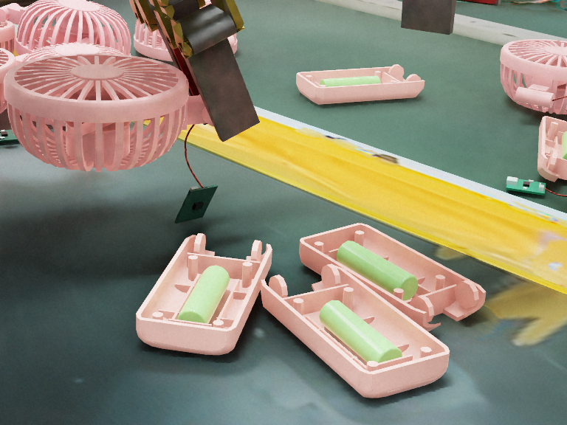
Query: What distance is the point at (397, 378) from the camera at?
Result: 44.4 centimetres
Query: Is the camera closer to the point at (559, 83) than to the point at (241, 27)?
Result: no
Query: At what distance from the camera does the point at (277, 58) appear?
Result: 95.2 centimetres
